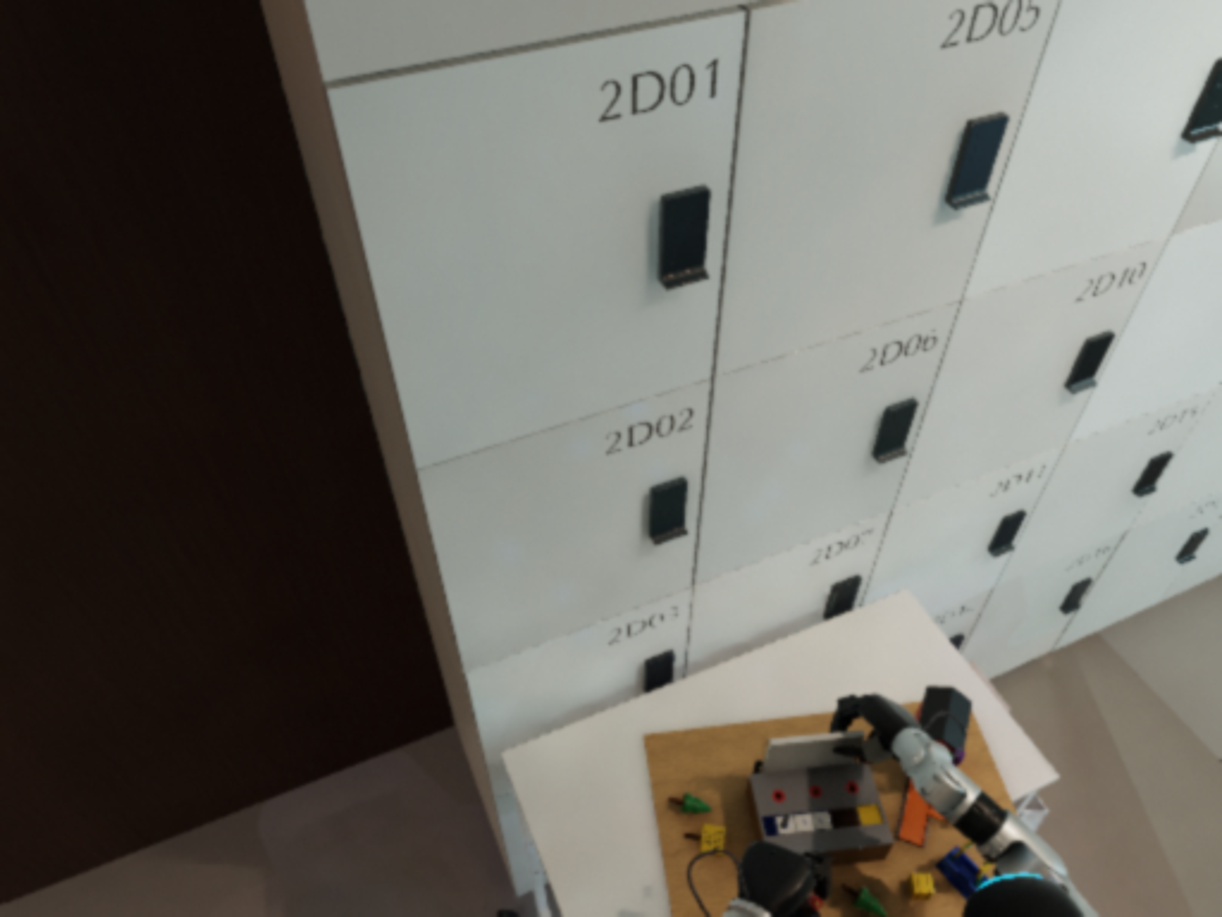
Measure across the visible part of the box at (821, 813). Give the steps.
Real span ≈ 19.8 cm
Edge pixels: (749, 813), (885, 813)
Span in pixels = 885 - 749 = 136 px
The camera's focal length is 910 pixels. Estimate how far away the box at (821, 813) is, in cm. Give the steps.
Depth = focal length * real span / span in pixels = 910 * 19.8 / 136 = 132.5 cm
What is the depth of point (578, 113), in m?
0.82
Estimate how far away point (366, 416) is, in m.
1.55
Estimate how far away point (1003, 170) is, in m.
1.10
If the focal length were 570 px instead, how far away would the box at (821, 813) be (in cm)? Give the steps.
Depth = focal length * real span / span in pixels = 570 * 19.8 / 136 = 83.0 cm
